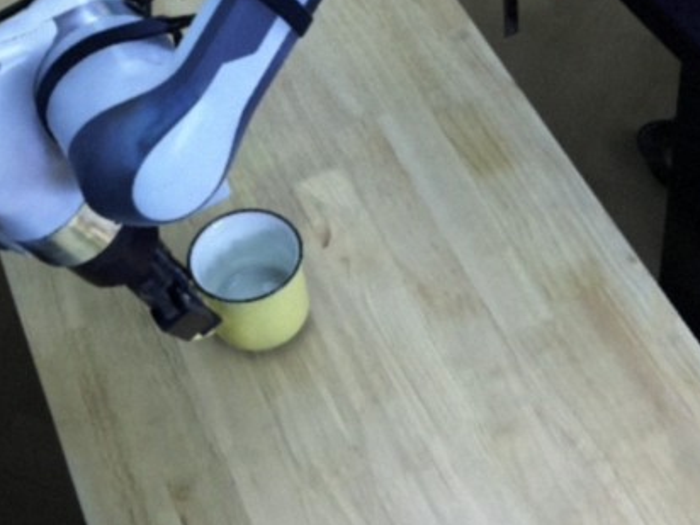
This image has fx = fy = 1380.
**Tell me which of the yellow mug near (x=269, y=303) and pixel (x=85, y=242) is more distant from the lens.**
yellow mug near (x=269, y=303)

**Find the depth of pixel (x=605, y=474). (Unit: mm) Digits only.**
1073

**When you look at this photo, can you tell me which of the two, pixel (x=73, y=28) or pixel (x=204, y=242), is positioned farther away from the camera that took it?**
pixel (x=204, y=242)

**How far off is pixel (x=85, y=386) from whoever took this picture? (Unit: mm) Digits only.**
1173

